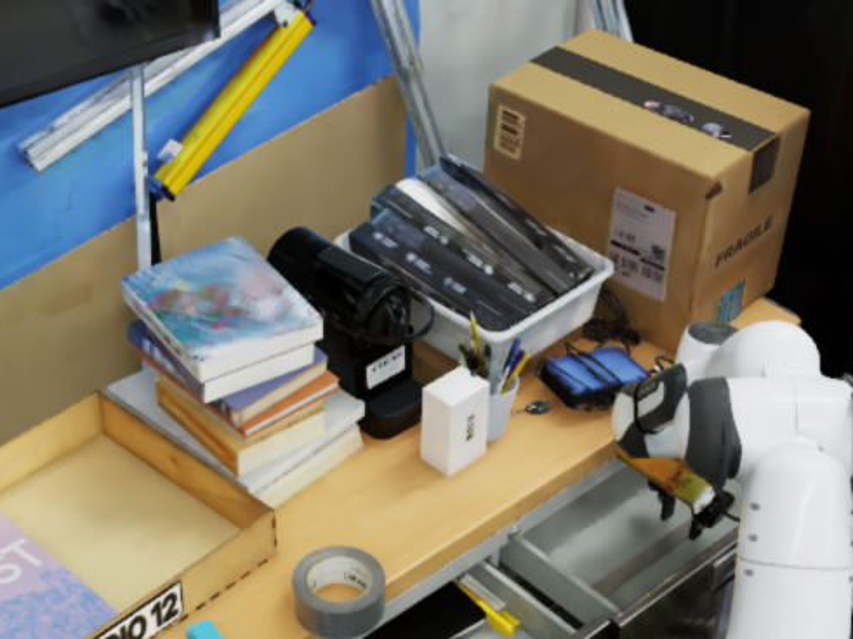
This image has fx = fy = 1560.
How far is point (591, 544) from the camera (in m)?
2.230
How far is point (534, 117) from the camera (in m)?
2.282
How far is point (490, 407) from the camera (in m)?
2.111
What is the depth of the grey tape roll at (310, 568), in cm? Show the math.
Real size ≈ 11.2 cm
Edge pixels: (291, 592), (385, 592)
Size in the image = 385 − 291 = 94 px
Distance = focal length × real size ÷ size in the image = 1560 × 11.2 ÷ 94 = 185.9 cm
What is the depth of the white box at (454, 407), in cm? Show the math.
Real size ≈ 14.3 cm
Edge pixels: (453, 473), (456, 368)
Size in the image = √((456 − 453)² + (473 − 368)²) = 105 px
Distance = focal length × real size ÷ size in the image = 1560 × 14.3 ÷ 105 = 212.5 cm
